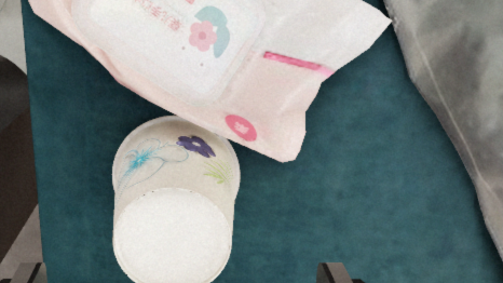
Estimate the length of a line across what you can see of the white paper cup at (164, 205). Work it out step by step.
Physical size ≈ 5.6 cm
Opposite edges: (114, 205), (234, 205)
Apparent size = 234 - 114 = 120 px
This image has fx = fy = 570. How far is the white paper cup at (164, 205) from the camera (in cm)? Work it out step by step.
Depth = focal length * physical size / apparent size = 570 * 5.6 / 120 = 26.6 cm
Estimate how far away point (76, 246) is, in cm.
34.2
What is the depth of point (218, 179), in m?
0.269
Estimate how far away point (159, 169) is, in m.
0.260
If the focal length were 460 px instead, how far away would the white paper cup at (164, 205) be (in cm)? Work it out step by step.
Depth = focal length * physical size / apparent size = 460 * 5.6 / 120 = 21.5 cm
